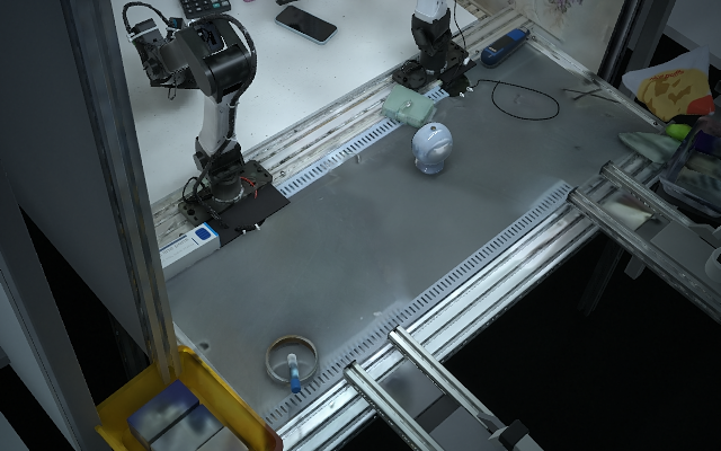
Question: What depth would a depth sensor at the camera report for the surface at (257, 10)? A rough figure will do.
Answer: 2.3 m

Question: What depth would a depth sensor at the camera report for the light green case located at (416, 114)? A rough figure will do.
Answer: 2.0 m

Question: What depth would a depth sensor at the camera report for the black phone located at (314, 28)? A rough figure will do.
Answer: 2.2 m

Question: What depth would a depth sensor at the camera report for the surface at (196, 132)? A rough figure will do.
Answer: 2.0 m

Question: What depth would a depth sensor at the camera report for the surface at (7, 97)? A rough figure will do.
Answer: 1.5 m

Question: What depth would a depth sensor at the camera report for the box located at (178, 399)? A rough figure will do.
Answer: 1.6 m

Question: Tell me how far into the scene the surface at (593, 261) sits, measured from the camera. A rough figure will do.
Answer: 2.8 m

Question: Tell me how far into the scene the surface at (389, 125) sits, measured from the camera. A rough figure will do.
Answer: 2.1 m

